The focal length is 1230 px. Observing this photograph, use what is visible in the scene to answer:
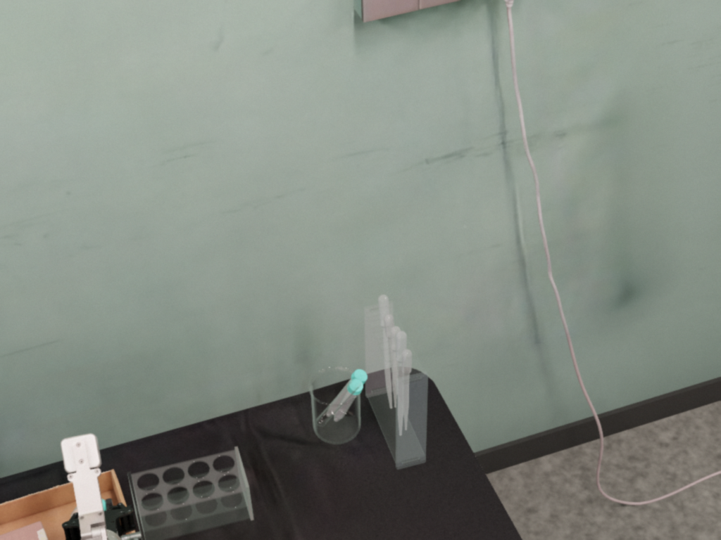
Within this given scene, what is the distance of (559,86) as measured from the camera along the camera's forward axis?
2049 millimetres

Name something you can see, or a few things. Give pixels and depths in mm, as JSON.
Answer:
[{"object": "clear test tube rack", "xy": [198, 503], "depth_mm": 1726}, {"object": "clear glass beaker", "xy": [344, 415], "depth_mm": 1763}]

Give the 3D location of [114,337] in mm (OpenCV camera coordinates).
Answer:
(-412, 114, 2057)

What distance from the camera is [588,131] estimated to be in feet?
7.026

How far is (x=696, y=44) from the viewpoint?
82.63 inches

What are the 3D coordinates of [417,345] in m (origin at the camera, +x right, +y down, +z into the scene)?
(0.108, 0.145, 2.351)

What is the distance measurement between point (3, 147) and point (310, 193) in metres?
0.502

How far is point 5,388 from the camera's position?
2043 millimetres

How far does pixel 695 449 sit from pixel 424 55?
50.67 inches

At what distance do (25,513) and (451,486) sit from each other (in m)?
0.600

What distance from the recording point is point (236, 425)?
1839mm

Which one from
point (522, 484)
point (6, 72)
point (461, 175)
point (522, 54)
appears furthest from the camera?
point (522, 484)

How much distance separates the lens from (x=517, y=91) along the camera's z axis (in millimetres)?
1911

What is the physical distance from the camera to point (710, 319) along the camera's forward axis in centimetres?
264.3

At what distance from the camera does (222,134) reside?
1.866 m

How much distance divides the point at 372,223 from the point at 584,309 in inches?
22.98

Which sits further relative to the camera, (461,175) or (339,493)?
(461,175)

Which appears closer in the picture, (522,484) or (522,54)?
(522,54)
